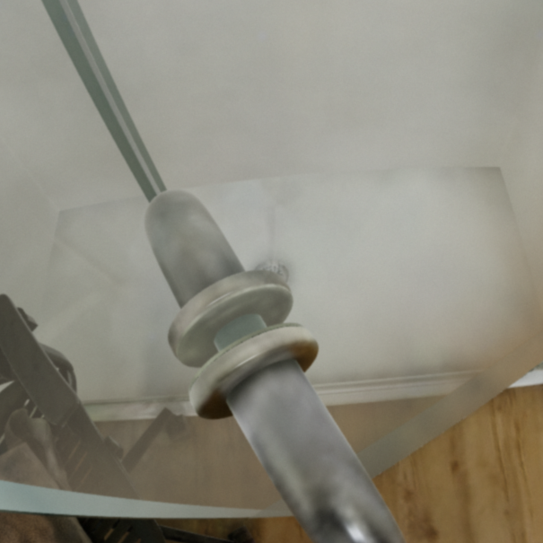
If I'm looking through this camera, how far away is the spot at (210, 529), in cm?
approximately 111.5 cm
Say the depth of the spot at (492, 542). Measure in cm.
approximately 99.0 cm
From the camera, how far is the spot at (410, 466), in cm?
approximately 111.8 cm
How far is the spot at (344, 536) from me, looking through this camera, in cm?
approximately 8.7 cm
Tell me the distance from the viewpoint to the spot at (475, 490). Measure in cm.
approximately 106.1 cm
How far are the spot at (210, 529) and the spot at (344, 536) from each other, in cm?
approximately 119.8 cm
